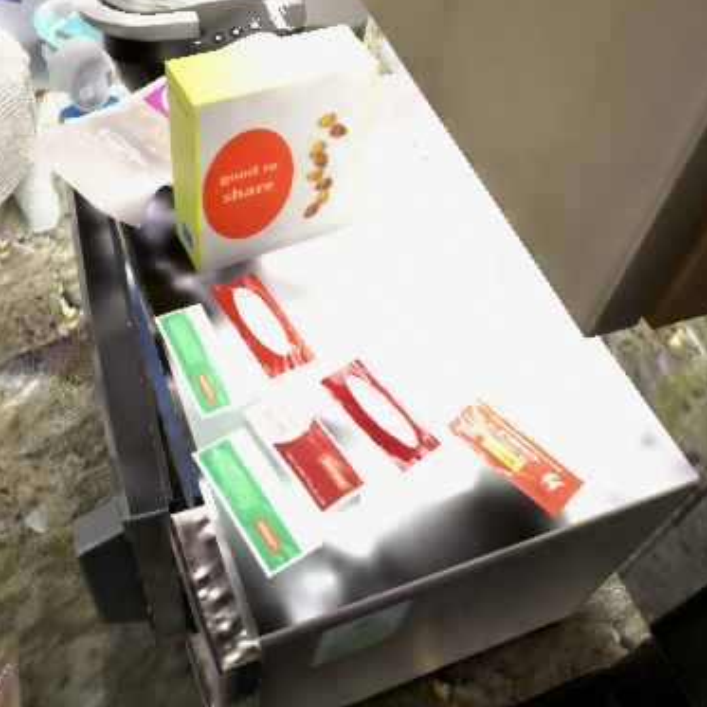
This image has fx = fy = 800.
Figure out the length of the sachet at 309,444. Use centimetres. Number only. 8.6
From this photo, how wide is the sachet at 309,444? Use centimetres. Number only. 3.6
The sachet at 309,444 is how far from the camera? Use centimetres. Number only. 50.6
